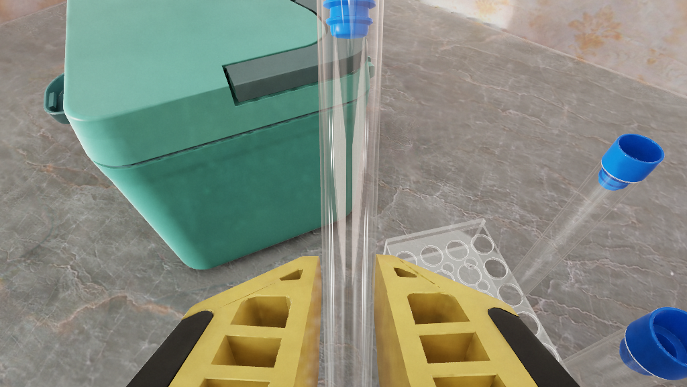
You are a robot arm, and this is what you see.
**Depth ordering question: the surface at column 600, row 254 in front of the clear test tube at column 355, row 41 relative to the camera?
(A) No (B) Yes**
(A)

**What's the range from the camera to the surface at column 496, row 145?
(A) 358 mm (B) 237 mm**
(A)

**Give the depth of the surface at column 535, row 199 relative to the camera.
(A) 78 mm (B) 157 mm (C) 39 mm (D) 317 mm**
(D)

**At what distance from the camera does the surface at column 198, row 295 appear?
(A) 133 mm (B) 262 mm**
(B)

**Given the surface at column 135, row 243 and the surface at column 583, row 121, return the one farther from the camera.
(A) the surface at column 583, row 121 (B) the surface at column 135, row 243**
(A)

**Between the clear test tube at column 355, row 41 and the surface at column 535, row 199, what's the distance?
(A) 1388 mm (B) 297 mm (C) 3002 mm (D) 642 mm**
(B)

